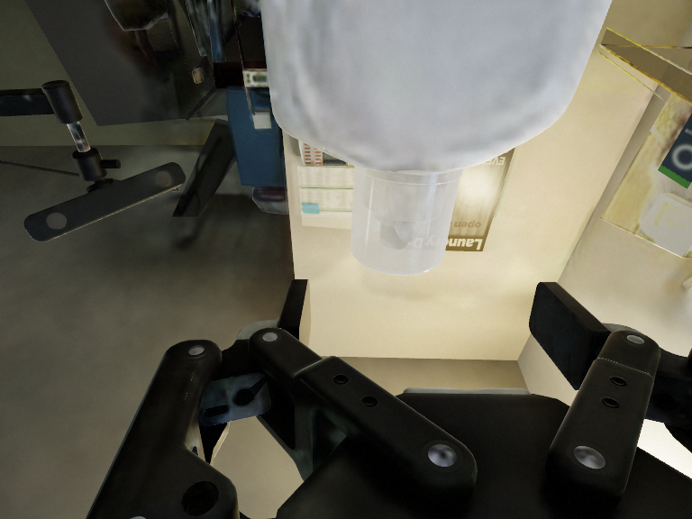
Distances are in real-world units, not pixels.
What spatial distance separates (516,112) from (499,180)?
100.4 cm

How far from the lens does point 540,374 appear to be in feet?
4.932

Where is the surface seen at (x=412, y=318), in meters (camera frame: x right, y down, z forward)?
(0.248, 0.221, 1.537)

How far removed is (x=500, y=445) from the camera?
8.1 centimetres

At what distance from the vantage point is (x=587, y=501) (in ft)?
0.220

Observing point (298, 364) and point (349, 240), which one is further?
point (349, 240)

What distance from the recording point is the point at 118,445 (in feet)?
4.642

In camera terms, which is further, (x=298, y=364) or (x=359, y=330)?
(x=359, y=330)

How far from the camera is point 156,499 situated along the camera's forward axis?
67mm

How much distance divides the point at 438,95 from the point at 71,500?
5.386 ft

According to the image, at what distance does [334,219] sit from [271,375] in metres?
1.146

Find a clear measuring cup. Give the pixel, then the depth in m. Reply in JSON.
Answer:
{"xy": [399, 232], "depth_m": 0.233}

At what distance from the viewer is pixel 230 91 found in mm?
1225

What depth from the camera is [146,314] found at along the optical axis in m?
1.870

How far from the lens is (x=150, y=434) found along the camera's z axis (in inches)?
3.13

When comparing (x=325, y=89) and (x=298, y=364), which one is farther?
(x=325, y=89)

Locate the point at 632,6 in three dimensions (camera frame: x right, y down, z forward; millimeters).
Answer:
(600, -530, 860)

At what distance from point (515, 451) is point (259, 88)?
1322mm
